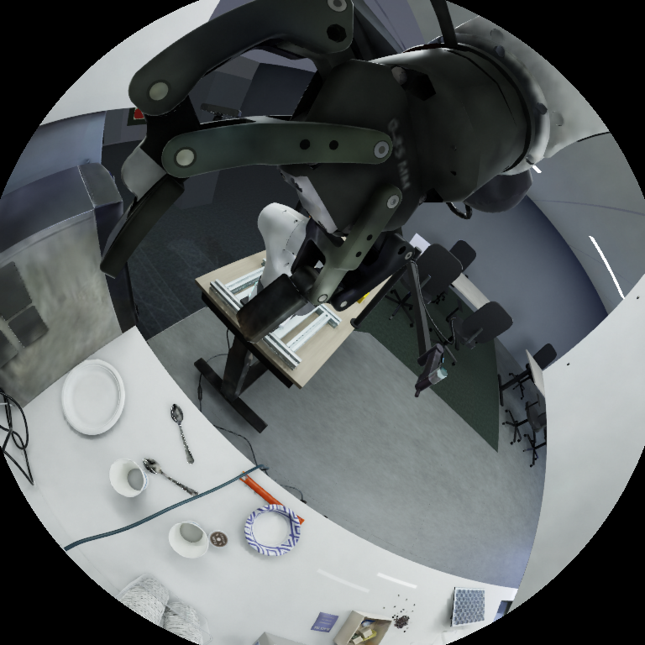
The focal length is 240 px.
Q1. How far away from the viewer does the white paper plate at pixel (91, 401) sit in cm? Reply in plain English.
A1. From the lens, the white paper plate at pixel (91, 401) is about 41.7 cm away.

Q2. How much distance lies between the patterned paper cup at pixel (189, 536) and the white paper plate at pixel (91, 401), point to point in cm? Reply in plain English.
A2. The actual distance between the patterned paper cup at pixel (189, 536) and the white paper plate at pixel (91, 401) is close to 44.7 cm.

Q3. how about the spot at pixel (297, 237), is it farther than 30 cm from the camera
Yes or no?
A3. yes

Q4. Estimate depth: the spot at pixel (360, 291). I need it in cm. Reply in plain English.
A4. The camera is separated from the spot at pixel (360, 291) by 13.1 cm.

Q5. The patterned paper cup at pixel (189, 536) is how far from the camera in cm? Reply in plain English.
A5. The estimated depth of the patterned paper cup at pixel (189, 536) from the camera is 34.7 cm.

Q6. So how far is the spot at pixel (478, 202) from the spot at pixel (305, 170) in cm? Reply in plain English.
A6. The spot at pixel (305, 170) lies at a distance from the spot at pixel (478, 202) of about 21.2 cm.

Q7. What is the direct line distance between the spot at pixel (297, 237) and the spot at pixel (322, 517) in cm? Reply in plain English.
A7. The straight-line distance between the spot at pixel (297, 237) and the spot at pixel (322, 517) is 78.8 cm.

Q8. Which is at less depth: the spot at pixel (305, 170) or the spot at pixel (255, 487)? Reply in plain English.
A8. Depth-wise, of the spot at pixel (305, 170) and the spot at pixel (255, 487), the nearer is the spot at pixel (305, 170).

